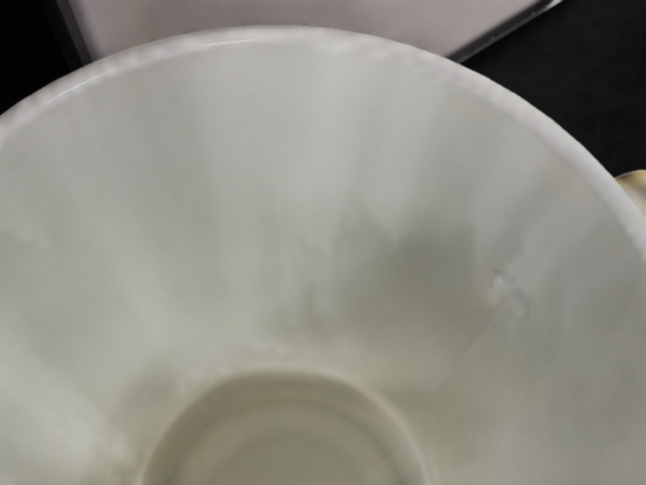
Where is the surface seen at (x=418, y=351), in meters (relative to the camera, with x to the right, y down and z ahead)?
(0.018, 0.020, 0.153)

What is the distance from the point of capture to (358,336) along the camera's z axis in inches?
6.36

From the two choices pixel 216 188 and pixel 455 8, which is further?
pixel 455 8

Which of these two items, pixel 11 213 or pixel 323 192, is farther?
pixel 323 192

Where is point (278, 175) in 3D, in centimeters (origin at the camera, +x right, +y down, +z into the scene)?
(-0.7, -1.0, 12.9)

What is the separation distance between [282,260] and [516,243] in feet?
0.153

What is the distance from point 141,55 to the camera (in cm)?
10.6

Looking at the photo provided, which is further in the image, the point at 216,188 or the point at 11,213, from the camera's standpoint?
the point at 216,188

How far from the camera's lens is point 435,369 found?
5.96 inches

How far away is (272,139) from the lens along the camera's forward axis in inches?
4.81

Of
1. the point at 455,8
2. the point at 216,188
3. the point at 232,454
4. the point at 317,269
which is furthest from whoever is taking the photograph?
the point at 455,8

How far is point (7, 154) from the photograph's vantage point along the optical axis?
102mm

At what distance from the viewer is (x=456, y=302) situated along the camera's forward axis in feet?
0.445

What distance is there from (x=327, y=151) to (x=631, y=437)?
57mm

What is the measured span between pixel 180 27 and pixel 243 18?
16mm

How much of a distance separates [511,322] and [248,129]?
0.159 ft

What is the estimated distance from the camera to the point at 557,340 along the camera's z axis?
11.5 centimetres

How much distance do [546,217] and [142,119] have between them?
2.18 inches

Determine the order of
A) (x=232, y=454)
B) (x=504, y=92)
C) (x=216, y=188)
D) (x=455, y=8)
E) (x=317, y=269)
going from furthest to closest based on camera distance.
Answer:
(x=455, y=8)
(x=232, y=454)
(x=317, y=269)
(x=216, y=188)
(x=504, y=92)

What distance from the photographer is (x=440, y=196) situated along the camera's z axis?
12.2 centimetres

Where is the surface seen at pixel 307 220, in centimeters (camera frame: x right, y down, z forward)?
(-0.3, -0.4, 13.8)

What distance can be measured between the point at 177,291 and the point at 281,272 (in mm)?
19

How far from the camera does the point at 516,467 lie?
12.9 centimetres
